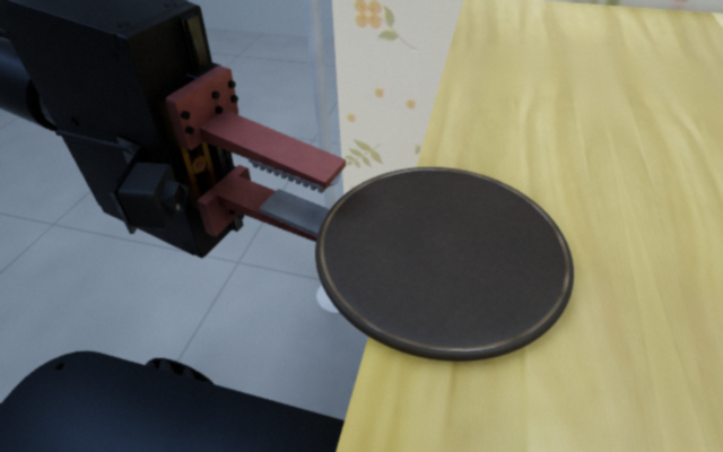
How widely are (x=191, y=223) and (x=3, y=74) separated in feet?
0.457

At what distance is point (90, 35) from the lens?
7.17 inches

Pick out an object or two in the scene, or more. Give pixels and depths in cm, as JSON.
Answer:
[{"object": "black round coaster", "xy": [499, 249], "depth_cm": 18.8}]

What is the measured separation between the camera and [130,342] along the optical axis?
1.001 meters

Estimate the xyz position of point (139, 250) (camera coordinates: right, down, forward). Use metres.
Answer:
(-0.615, 0.067, 1.208)

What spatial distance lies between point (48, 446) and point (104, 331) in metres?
0.521

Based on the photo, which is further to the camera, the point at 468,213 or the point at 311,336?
the point at 311,336

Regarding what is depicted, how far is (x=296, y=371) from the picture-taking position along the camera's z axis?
0.945 m

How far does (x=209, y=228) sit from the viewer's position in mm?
249

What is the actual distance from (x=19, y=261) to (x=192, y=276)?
49.2 cm

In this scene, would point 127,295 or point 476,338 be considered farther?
point 127,295

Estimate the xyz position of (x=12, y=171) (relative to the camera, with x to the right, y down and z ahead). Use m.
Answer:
(-1.183, -0.186, 1.479)

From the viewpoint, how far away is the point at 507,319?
0.163m

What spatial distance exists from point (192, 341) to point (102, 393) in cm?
40.8

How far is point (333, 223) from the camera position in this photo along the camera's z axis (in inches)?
7.93

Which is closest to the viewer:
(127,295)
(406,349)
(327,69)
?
(406,349)

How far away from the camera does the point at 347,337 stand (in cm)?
100.2

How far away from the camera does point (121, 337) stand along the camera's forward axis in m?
1.012
